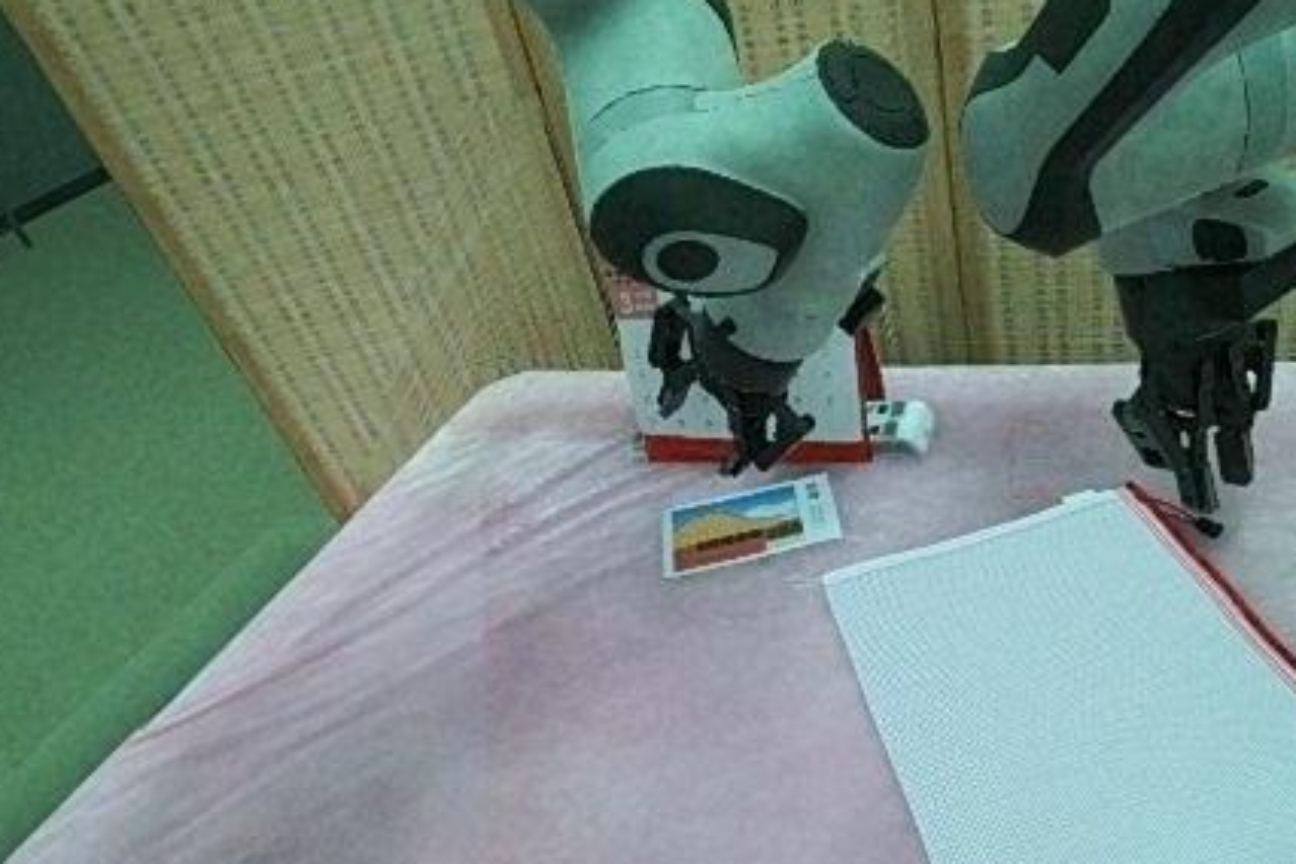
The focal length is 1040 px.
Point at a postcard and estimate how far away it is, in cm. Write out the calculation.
Position in the image: (765, 509)
Endpoints: (663, 545), (836, 505)
Size in pixels = √((836 - 663)² + (545 - 505)²) = 178 px
True size ≈ 14.2 cm
Depth = focal length · true size / size in pixels = 1040 · 14.2 / 178 = 83.0 cm
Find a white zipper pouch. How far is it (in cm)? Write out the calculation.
Position in the image: (1045, 765)
Endpoints: (907, 803), (1292, 653)
Size in pixels = √((1292 - 907)² + (803 - 653)²) = 413 px
True size ≈ 24.8 cm
Depth = focal length · true size / size in pixels = 1040 · 24.8 / 413 = 62.5 cm
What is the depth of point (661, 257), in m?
0.53
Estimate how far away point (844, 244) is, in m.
0.56
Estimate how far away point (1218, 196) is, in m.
0.56
